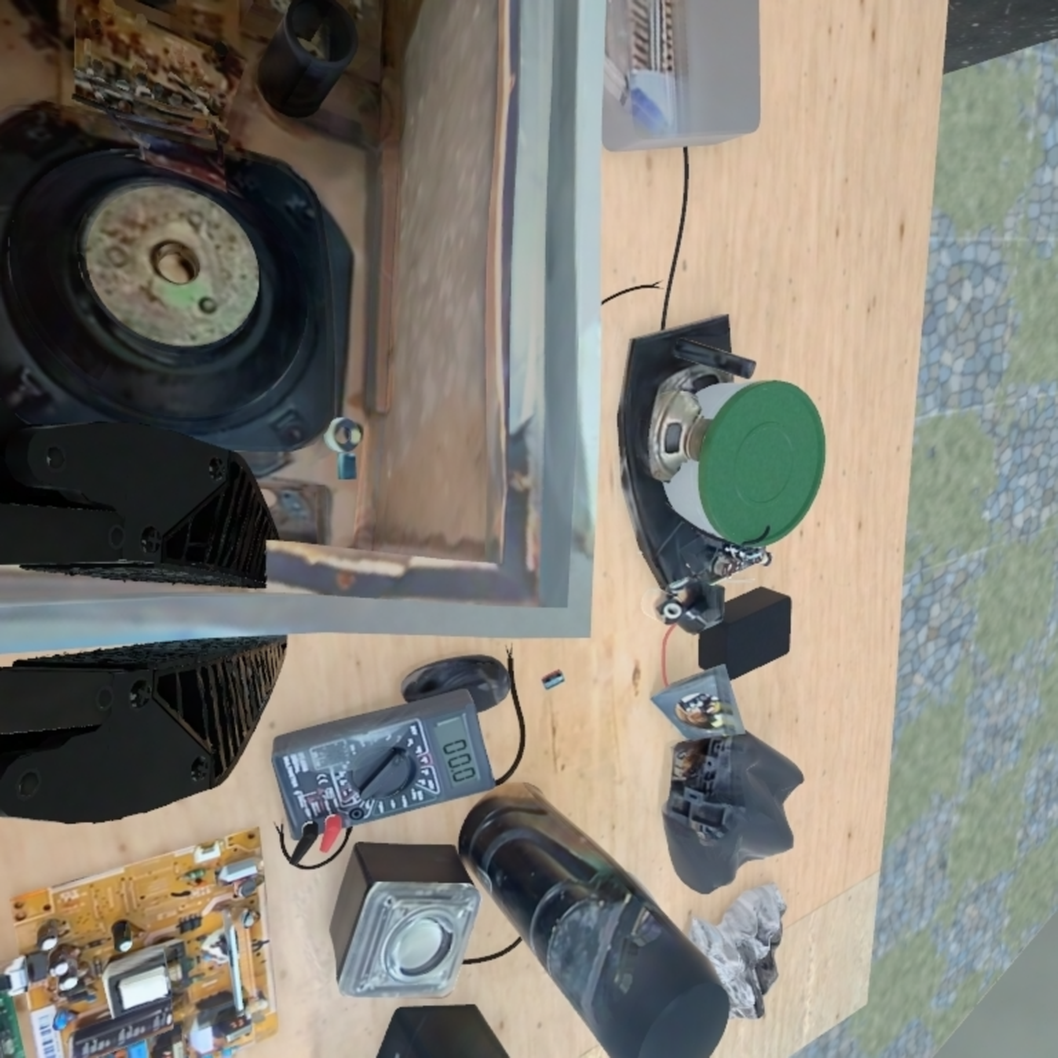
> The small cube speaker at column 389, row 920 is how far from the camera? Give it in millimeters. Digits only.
435
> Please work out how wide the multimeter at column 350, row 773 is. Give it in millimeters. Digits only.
66
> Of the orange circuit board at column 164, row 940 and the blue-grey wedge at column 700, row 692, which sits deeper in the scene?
blue-grey wedge
